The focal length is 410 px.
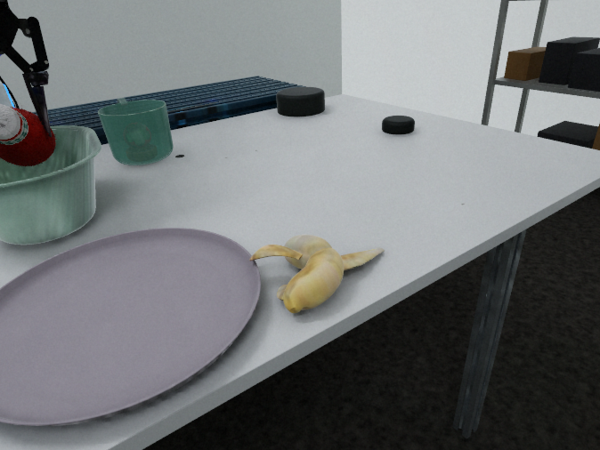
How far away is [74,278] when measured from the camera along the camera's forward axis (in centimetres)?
45.0

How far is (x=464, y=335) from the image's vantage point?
1334 millimetres

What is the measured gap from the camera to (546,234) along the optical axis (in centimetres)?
184.1

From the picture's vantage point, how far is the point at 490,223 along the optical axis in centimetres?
50.8

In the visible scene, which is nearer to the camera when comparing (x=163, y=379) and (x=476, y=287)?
(x=163, y=379)

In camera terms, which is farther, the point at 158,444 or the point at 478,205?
the point at 158,444

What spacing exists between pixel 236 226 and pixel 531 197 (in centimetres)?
40.9

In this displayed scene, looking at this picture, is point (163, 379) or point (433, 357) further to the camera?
point (433, 357)

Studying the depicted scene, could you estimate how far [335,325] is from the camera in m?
0.370

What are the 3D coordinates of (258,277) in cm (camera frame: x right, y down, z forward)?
(-4.1, 5.2, 40.5)

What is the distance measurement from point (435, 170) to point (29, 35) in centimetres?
59.8

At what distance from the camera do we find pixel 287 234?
1.690ft

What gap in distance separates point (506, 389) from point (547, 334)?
0.984 feet

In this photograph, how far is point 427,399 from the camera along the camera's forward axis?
113.3 cm

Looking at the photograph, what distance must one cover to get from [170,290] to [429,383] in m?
0.996

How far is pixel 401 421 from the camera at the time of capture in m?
1.080

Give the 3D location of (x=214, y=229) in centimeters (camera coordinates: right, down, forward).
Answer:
(-11.3, 0.5, 53.9)
